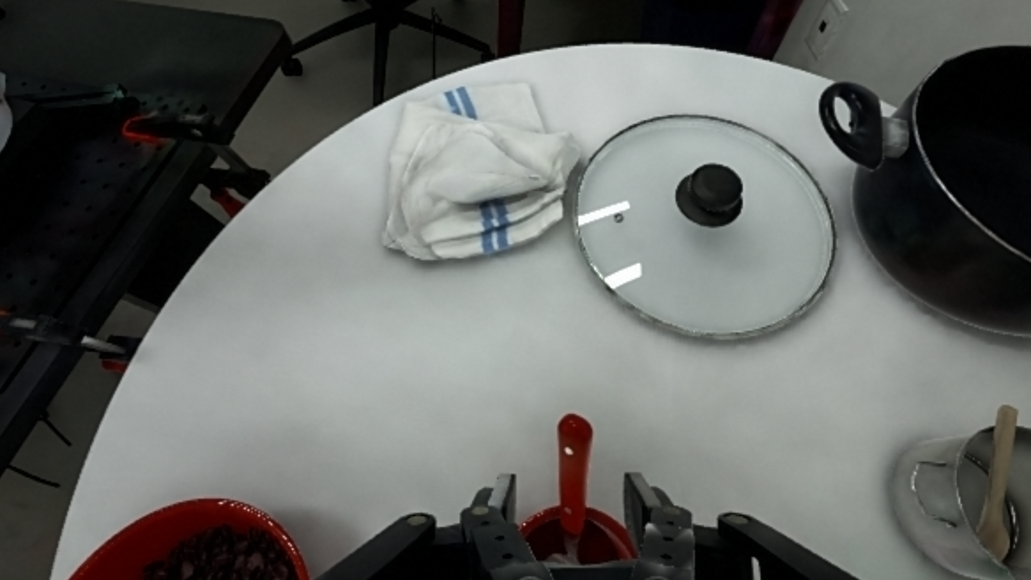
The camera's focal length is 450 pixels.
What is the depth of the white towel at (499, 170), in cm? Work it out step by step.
Actual span ≈ 18.2 cm
Endpoints: (389, 170), (571, 170)
Span in the image = 571 − 389 = 182 px
Depth = focal length × actual span ÷ span in the image = 450 × 18.2 ÷ 182 = 45.0 cm
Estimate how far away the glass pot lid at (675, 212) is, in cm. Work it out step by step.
Actual span ≈ 24.6 cm
Endpoints: (583, 166), (825, 287)
Span in the image = √((825 − 583)² + (287 − 166)²) = 271 px
Depth = focal length × actual span ÷ span in the image = 450 × 24.6 ÷ 271 = 40.8 cm
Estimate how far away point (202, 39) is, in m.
0.524
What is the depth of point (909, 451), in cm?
34.0
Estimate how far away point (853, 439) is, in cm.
35.6
